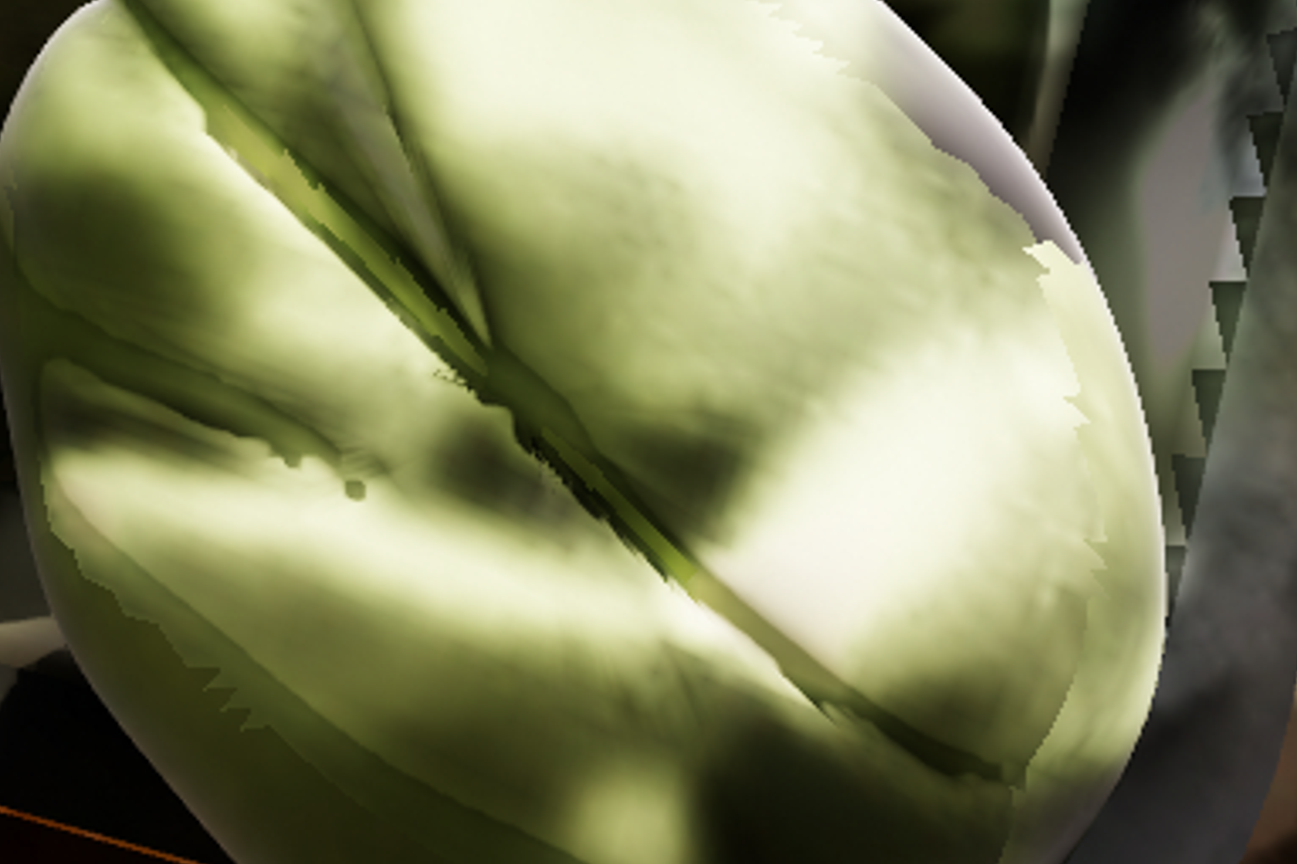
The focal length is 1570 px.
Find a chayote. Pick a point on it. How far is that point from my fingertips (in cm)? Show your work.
Where the fingertips would meet: pixel (618, 541), depth ≈ 8.0 cm
Chayote: pixel (739, 655), depth ≈ 6.6 cm
Forward = object depth - fingertip depth = 6.6 - 8.0 = -1.4 cm
Right of the fingertips ≈ 0.6 cm
Down from the fingertips ≈ 0.4 cm
Straight-line distance = sqrt(forward^2 + right^2 + down^2) = sqrt((-1.4)^2 + 0.6^2 + 0.4^2) = 1.6 cm
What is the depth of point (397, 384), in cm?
6.6
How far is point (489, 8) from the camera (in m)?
0.069
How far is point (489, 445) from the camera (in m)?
0.066
